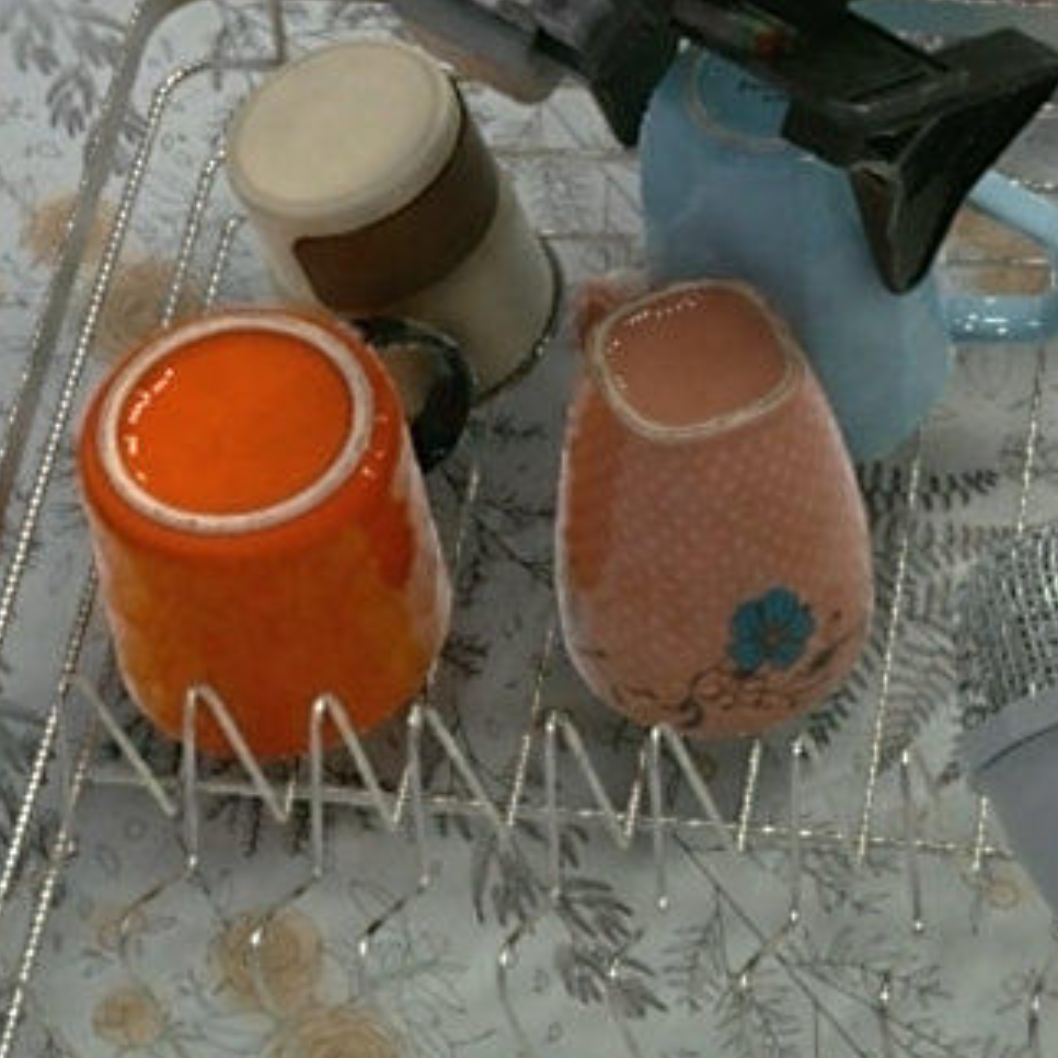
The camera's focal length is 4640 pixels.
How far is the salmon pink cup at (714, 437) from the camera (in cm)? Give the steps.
Actual span ≈ 12.2 cm
Opposite edges: (714, 276), (714, 736)
Span in the image = 736 − 276 = 460 px
Depth = focal length × actual span ÷ span in the image = 4640 × 12.2 ÷ 460 = 123.1 cm
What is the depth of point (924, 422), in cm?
126.2
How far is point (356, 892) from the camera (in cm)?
121.5
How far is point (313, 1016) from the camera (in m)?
1.191
